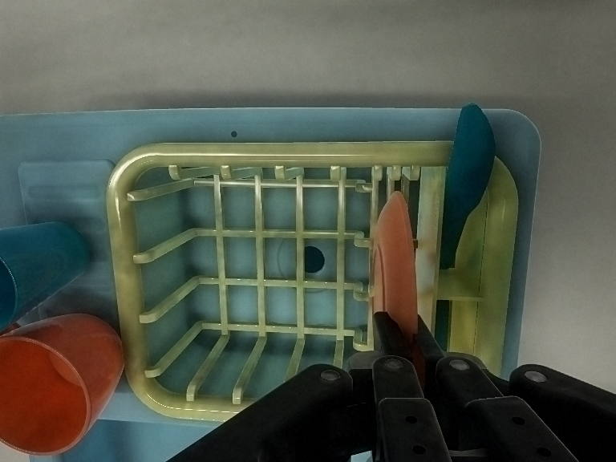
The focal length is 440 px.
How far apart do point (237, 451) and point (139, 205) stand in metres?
0.161

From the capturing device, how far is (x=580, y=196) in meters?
0.279

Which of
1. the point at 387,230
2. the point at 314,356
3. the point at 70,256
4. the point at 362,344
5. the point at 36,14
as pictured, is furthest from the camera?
the point at 36,14

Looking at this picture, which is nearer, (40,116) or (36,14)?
(40,116)

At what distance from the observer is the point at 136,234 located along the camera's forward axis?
21.3cm

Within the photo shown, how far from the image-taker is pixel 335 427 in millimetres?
111

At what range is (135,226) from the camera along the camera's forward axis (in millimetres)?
212

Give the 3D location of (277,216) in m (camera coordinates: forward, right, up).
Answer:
(0.264, -0.018, 0.009)

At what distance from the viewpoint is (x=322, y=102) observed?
287 millimetres

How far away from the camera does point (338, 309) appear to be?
267mm

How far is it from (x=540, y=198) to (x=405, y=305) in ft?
0.603

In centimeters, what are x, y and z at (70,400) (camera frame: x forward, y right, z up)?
(22.4, -12.2, -8.7)

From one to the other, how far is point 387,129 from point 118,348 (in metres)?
0.167

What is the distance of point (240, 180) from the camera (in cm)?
25.7

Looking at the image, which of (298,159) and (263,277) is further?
(263,277)

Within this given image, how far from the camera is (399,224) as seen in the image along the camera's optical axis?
164 mm

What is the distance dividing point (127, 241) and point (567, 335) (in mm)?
287
